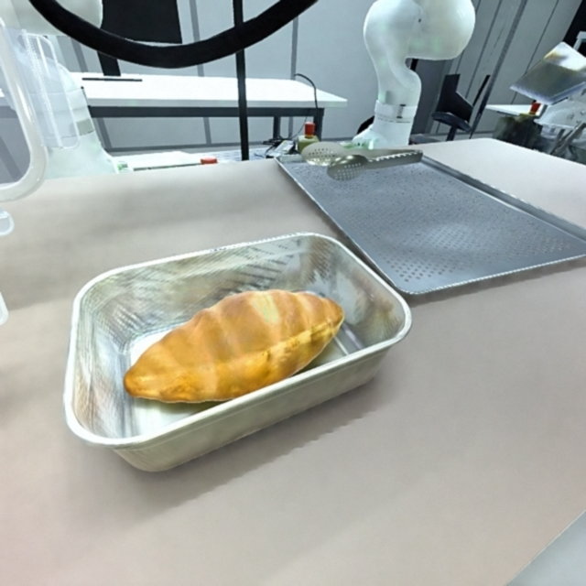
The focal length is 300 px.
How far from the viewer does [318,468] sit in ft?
0.542

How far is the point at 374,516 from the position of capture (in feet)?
0.491

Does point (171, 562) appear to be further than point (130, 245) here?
No

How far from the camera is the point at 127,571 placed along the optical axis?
0.130 metres

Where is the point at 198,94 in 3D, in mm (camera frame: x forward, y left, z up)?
(1010, 322, 673)

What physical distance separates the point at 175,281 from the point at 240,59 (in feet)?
2.699

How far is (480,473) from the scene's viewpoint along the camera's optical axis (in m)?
0.167

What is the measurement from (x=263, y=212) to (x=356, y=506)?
1.111 feet

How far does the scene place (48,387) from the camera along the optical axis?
194mm

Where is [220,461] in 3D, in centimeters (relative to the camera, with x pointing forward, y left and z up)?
(16.6, 4.0, -9.3)

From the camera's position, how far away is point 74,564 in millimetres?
131

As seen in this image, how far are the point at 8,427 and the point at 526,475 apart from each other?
29.9 centimetres

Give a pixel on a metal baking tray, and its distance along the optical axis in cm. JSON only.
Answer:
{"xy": [408, 287], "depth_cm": 28.9}

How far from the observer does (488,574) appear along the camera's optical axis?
0.443ft

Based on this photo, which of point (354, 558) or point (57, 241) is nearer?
point (354, 558)

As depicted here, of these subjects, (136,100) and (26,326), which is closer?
(26,326)

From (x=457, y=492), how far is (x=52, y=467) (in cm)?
21.7

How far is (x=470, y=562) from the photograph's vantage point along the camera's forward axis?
138 millimetres
